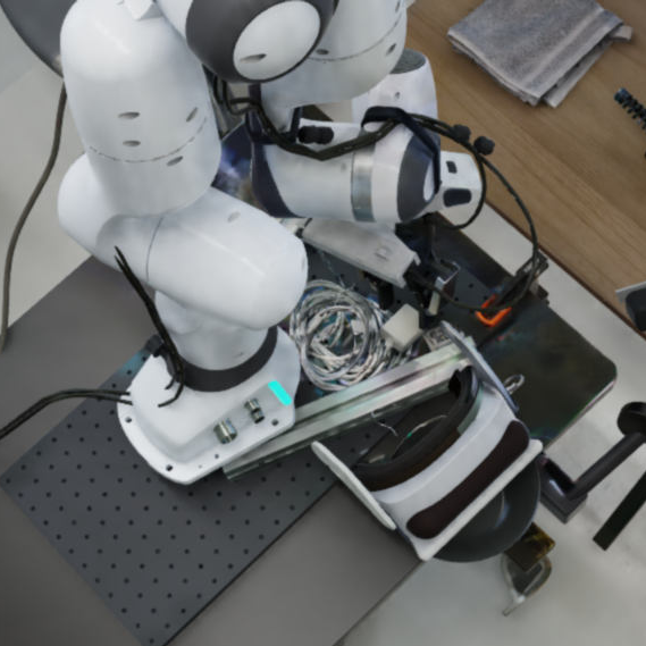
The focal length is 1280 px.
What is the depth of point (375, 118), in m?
1.244
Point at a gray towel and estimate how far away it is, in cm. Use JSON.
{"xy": [553, 51], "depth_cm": 174.9}
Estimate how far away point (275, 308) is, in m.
1.151
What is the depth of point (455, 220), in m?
2.501
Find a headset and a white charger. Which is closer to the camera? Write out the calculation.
Headset: pixel (454, 476), depth ≈ 138.7 cm
White charger: pixel (407, 323), depth ≈ 153.5 cm
Depths: 138.7 < 153.5
Closer: headset
